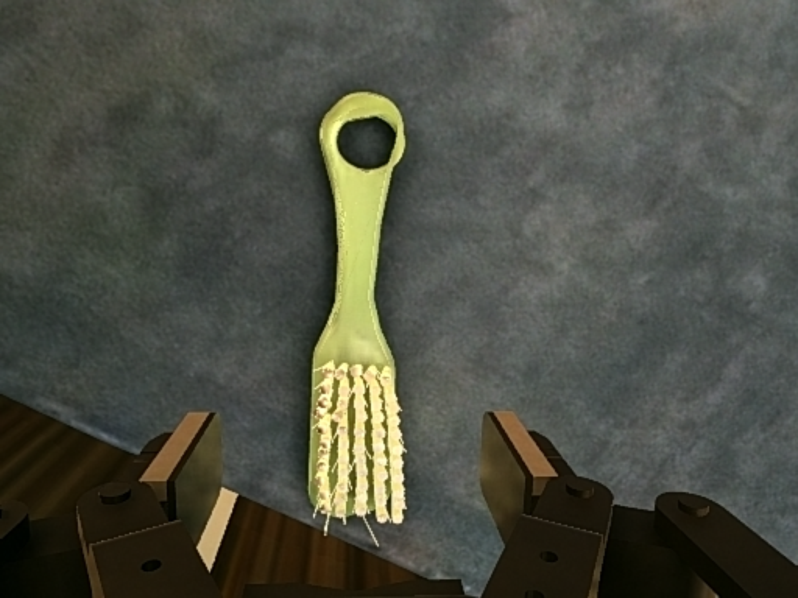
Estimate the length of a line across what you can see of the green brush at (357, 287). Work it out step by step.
True span ≈ 15.4 cm
Endpoints: (357, 92), (357, 515)
Apparent span = 515 - 92 = 423 px
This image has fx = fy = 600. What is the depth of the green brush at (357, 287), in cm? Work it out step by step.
Depth = focal length * true span / apparent span = 600 * 15.4 / 423 = 21.8 cm
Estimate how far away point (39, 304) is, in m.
0.22
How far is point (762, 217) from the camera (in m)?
0.23
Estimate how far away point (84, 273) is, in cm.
21.8
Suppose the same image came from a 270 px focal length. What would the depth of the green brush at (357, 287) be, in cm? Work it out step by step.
Depth = focal length * true span / apparent span = 270 * 15.4 / 423 = 9.8 cm
